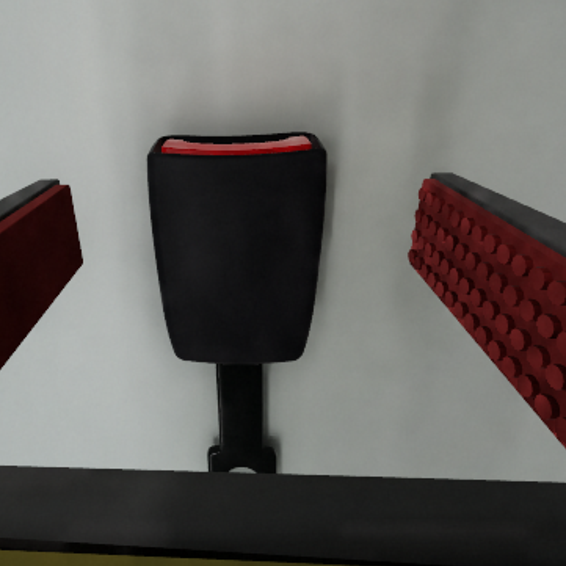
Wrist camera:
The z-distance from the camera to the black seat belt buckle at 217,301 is 123 mm.
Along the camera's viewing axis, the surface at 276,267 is 119 mm out.
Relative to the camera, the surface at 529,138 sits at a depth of 144 mm.
